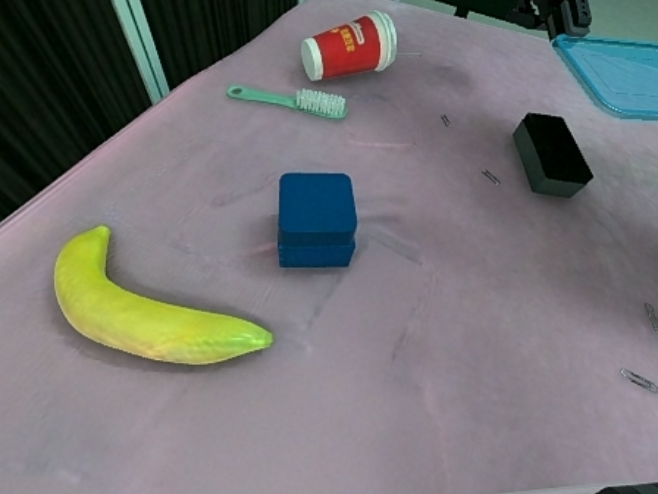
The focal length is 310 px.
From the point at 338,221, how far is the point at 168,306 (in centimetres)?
14.1

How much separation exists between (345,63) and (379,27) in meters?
0.067

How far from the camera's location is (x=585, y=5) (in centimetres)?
29.0

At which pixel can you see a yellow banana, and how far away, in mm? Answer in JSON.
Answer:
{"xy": [119, 322], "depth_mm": 210}

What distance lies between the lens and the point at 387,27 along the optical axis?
1.357ft

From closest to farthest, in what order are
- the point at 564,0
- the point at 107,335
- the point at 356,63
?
the point at 107,335 < the point at 564,0 < the point at 356,63

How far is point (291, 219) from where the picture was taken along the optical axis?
242 mm

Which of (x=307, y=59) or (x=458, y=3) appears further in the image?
(x=458, y=3)

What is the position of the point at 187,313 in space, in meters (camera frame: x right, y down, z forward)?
(-0.104, 0.048, 0.226)

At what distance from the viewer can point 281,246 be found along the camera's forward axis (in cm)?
25.4

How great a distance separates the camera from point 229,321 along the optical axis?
0.225 metres

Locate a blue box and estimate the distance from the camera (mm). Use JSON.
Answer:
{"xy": [331, 221], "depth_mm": 245}

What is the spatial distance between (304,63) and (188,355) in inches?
16.99

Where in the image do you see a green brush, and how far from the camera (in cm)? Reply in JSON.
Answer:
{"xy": [300, 102], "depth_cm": 41.3}

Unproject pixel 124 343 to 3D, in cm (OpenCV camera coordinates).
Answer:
(-14.0, 6.5, 21.3)

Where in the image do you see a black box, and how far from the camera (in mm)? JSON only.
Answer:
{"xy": [539, 137], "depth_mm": 366}

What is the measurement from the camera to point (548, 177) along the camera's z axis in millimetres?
345

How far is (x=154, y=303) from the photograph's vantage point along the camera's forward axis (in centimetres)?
22.5

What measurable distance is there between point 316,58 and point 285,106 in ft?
0.267

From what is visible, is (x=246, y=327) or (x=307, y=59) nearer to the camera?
(x=246, y=327)

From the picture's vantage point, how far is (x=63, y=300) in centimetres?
22.0
